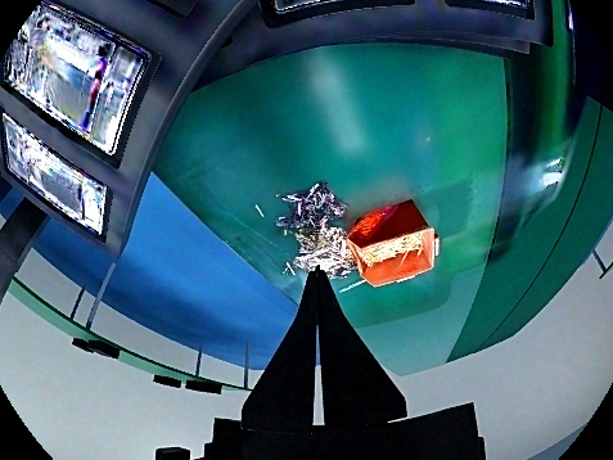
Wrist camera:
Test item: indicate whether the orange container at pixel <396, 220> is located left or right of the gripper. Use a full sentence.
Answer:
For alignment with the orange container at pixel <396, 220>, the direction of travel is right.
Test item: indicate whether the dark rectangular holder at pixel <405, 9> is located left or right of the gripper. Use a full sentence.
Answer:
For alignment with the dark rectangular holder at pixel <405, 9>, the direction of travel is right.
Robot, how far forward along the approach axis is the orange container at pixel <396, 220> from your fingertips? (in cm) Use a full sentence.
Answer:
To be level with the orange container at pixel <396, 220>, the gripper must still advance 16.6 centimetres.
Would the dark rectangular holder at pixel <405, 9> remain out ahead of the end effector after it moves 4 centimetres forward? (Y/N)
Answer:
Y
